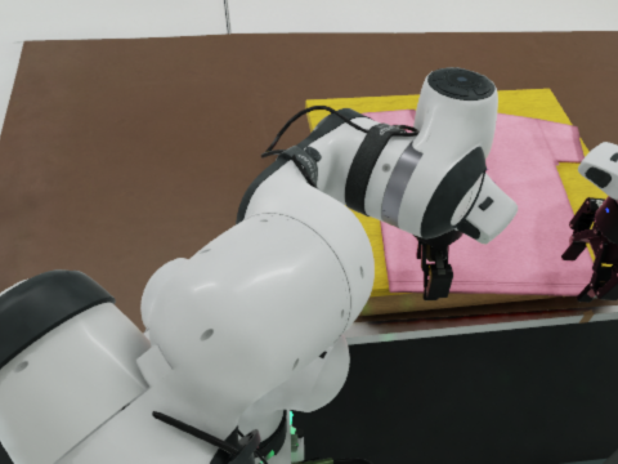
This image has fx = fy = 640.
Q: What's the range from the camera to the spot at (195, 442)?
A: Roughly 37.7 centimeters
Q: How far away from the viewer does the spot at (410, 50) sit?
A: Roughly 151.2 centimeters
Q: Out of the spot at (116, 143) and the spot at (175, 307), which one is the farther away?
A: The spot at (116, 143)
Q: Compared with the spot at (286, 116), is the spot at (410, 334) farther from the camera? True or false?
A: False
